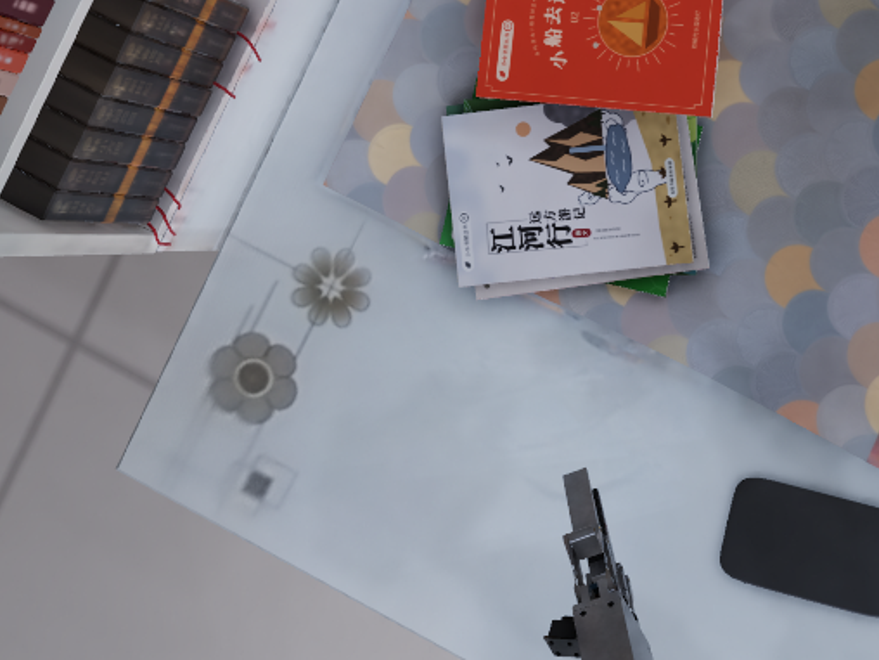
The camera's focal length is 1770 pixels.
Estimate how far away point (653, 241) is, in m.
1.640
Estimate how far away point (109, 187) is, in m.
1.438
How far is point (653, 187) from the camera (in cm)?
164.4
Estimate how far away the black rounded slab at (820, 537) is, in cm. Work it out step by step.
Physical size ≈ 9.7 cm
Opposite edges: (804, 599), (832, 495)
Size in the image = √((832 − 804)² + (599 − 495)²) = 108 px
Depth = focal length × physical size ÷ size in the image = 1770 × 9.7 ÷ 108 = 159.0 cm
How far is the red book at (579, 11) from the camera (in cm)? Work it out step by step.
Physical size ≈ 21.9 cm
Opposite edges: (486, 4), (721, 24)
Size in the image = √((721 − 486)² + (24 − 4)²) = 236 px
Depth = focal length × physical size ÷ size in the image = 1770 × 21.9 ÷ 236 = 164.2 cm
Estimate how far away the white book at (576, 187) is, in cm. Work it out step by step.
Physical size ≈ 22.1 cm
Opposite edges: (450, 201), (683, 176)
Size in the image = √((683 − 450)² + (201 − 176)²) = 234 px
Depth = focal length × physical size ÷ size in the image = 1770 × 22.1 ÷ 234 = 167.2 cm
